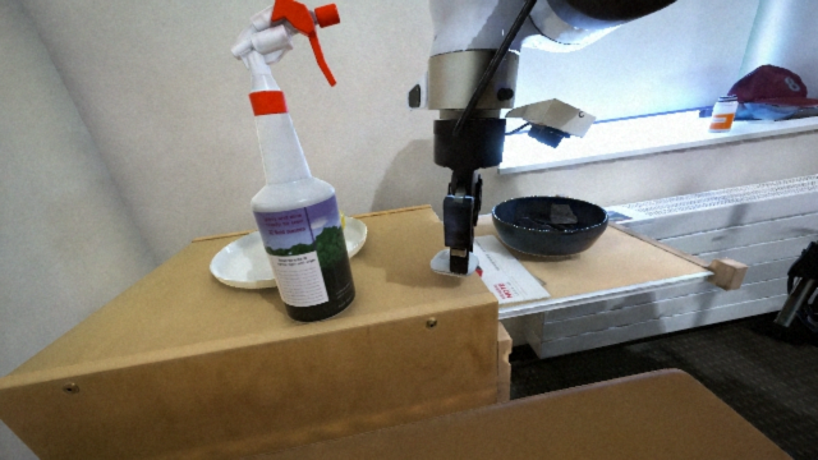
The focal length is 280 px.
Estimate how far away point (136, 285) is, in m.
0.464
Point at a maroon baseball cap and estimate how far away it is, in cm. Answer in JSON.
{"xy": [786, 92], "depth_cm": 94.7}
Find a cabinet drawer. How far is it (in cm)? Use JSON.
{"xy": [502, 358], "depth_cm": 36.7}
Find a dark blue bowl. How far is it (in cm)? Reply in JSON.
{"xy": [593, 222], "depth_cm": 49.7}
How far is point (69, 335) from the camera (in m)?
0.358
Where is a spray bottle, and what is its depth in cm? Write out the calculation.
Pixel: (299, 229)
Opposite edges: (264, 115), (332, 317)
Size in the image = sqrt((332 - 264)^2 + (317 - 115)^2) = 213 px
Actual size ≈ 22.4 cm
Distance = focal length * actual size / size in the image = 280 * 22.4 / 213 = 29.4 cm
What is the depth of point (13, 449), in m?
0.431
